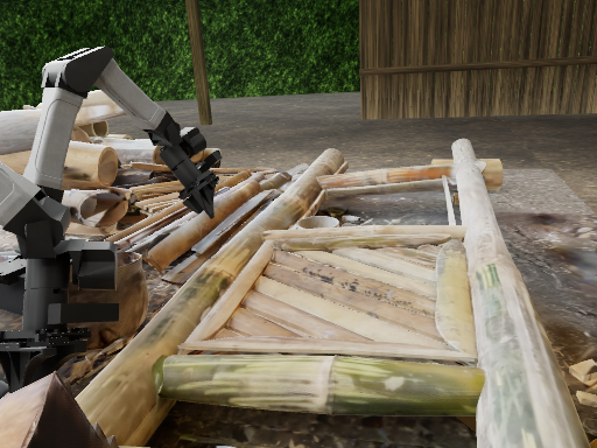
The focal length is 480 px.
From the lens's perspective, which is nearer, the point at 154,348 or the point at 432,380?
the point at 432,380

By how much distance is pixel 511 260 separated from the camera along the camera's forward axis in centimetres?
75.4

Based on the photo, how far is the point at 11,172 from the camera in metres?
0.645

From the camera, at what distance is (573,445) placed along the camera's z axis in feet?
1.292

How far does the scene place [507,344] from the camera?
53.3 cm

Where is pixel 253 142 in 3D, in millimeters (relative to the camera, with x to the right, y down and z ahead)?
(-277, -501, 2964)

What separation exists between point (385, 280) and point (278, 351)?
0.832 feet

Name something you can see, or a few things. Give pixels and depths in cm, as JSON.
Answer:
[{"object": "grey bamboo strip", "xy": [206, 245], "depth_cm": 113.3}, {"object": "long curved bamboo strip", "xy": [163, 245], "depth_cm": 105.9}]

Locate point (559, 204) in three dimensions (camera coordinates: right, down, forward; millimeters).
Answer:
(781, -58, 1437)

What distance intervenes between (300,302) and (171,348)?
20.6 cm

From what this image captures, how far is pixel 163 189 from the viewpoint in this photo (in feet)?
4.678

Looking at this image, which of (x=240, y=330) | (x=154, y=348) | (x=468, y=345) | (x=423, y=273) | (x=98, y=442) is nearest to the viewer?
(x=98, y=442)

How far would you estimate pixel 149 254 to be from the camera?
1.037 m

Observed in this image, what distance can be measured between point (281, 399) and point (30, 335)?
1.154 ft

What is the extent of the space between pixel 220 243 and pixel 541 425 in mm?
880

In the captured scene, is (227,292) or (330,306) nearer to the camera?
(330,306)

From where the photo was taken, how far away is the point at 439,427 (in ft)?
1.955

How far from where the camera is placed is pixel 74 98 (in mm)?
958
